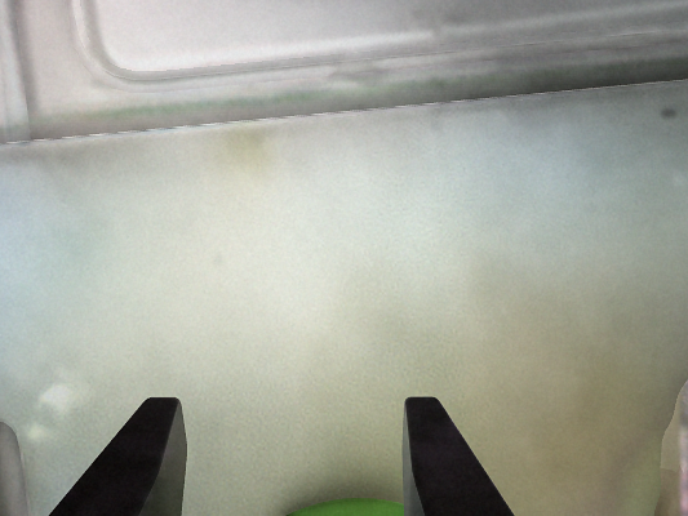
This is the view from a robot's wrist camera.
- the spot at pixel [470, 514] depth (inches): 4
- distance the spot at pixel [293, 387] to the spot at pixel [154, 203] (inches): 2
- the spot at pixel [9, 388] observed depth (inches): 9
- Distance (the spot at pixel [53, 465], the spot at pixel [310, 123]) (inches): 4
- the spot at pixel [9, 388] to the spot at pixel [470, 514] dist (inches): 6
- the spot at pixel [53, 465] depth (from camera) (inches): 9
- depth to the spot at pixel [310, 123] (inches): 9
